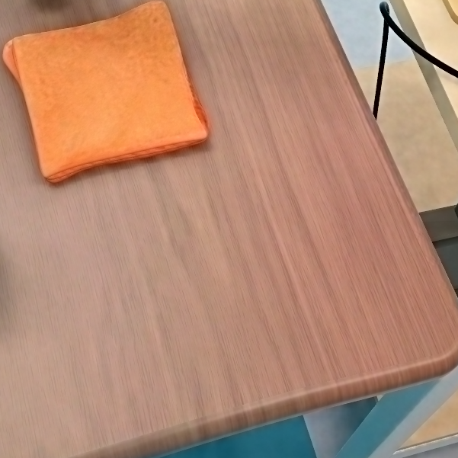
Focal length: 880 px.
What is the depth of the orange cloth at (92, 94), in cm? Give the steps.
Real size ≈ 10.1 cm
Edges: (28, 112), (186, 69)
Size in the image = √((186 − 28)² + (112 − 69)²) = 164 px
Depth = focal length × real size ÷ size in the image = 880 × 10.1 ÷ 164 = 54.2 cm
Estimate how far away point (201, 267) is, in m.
0.508
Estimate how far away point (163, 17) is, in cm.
57.0
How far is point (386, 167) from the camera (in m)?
0.555
